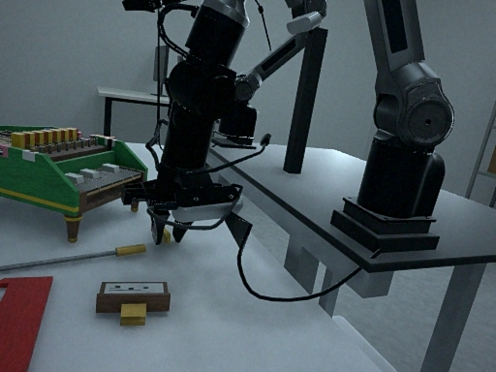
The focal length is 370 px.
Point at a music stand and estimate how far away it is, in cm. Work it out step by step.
Position in the image: (111, 295)
Edges: (96, 304), (169, 304)
Apparent size = 169 - 96 = 73 px
True size ~ 7.1 cm
Distance from the camera = focal length * true size / apparent size = 370 * 7.1 / 73 = 36.0 cm
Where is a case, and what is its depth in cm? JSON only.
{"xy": [34, 155], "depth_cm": 48.0}
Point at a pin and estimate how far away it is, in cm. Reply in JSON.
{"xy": [134, 251], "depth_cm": 49.9}
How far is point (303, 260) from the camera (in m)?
0.569
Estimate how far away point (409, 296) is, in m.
2.039
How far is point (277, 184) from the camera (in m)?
0.686
